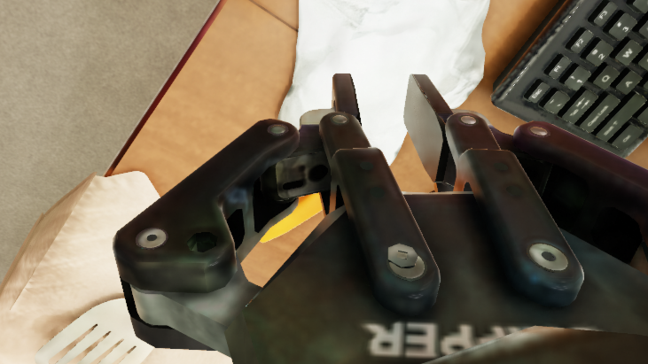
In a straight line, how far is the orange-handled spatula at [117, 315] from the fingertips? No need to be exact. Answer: 32cm
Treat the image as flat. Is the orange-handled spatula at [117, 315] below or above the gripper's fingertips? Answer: below
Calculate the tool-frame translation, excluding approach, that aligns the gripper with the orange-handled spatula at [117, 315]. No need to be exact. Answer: left 19cm, then down 24cm
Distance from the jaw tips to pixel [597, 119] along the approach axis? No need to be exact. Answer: 10cm
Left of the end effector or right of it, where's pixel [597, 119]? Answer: right
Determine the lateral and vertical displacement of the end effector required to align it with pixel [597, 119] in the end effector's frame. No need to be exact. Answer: right 17cm, then down 7cm
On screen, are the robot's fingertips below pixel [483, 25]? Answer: yes
